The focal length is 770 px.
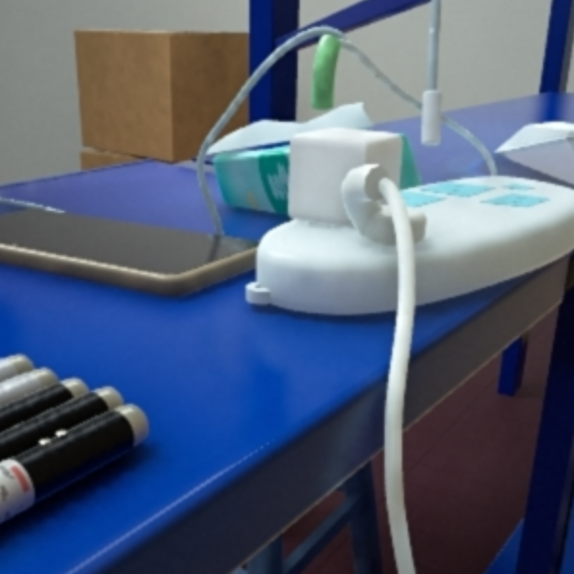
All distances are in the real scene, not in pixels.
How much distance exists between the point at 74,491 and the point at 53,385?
0.043 m

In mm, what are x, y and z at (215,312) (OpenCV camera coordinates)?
(-32, 12, 338)

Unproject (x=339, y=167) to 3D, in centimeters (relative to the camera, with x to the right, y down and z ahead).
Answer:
(2.4, -5.5, 36.2)

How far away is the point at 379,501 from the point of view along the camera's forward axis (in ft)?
4.714

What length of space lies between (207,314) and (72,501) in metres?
0.145

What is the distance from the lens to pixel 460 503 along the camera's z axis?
4.719ft

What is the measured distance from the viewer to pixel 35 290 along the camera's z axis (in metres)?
0.360

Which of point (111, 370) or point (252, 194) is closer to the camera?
point (111, 370)

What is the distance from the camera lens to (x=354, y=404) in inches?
10.48

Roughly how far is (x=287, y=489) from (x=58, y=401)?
76 mm

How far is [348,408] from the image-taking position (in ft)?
0.863

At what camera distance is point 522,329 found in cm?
41.1

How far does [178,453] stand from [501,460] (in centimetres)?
148.0

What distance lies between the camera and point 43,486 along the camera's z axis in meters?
0.193

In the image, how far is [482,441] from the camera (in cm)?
166.3
